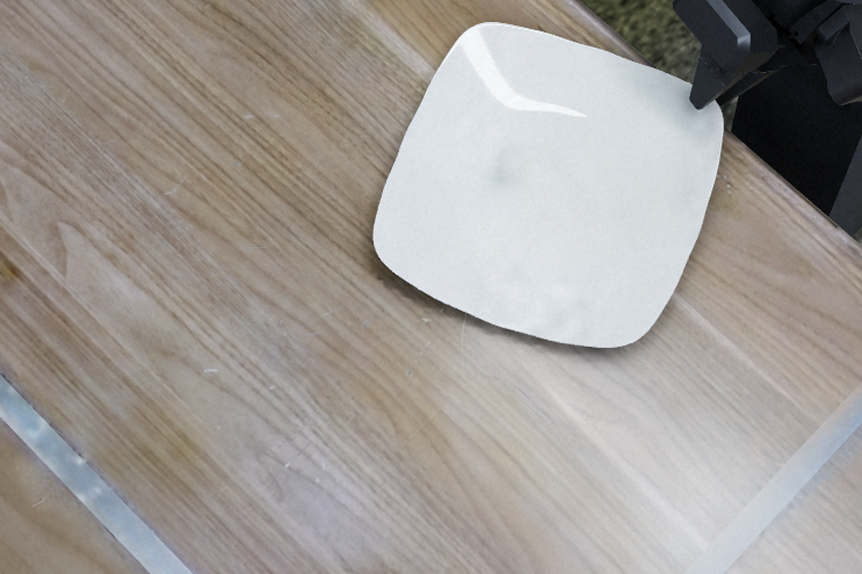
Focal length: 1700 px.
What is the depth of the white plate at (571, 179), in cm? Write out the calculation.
Physical size ≈ 21.1 cm
Edges: (404, 135), (695, 240)
Apparent size = √((695 - 404)² + (240 - 135)²) = 309 px
Depth = focal length · physical size / apparent size = 1700 · 21.1 / 309 = 116.1 cm
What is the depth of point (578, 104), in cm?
118.5
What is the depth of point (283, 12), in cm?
121.8
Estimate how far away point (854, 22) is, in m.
1.078
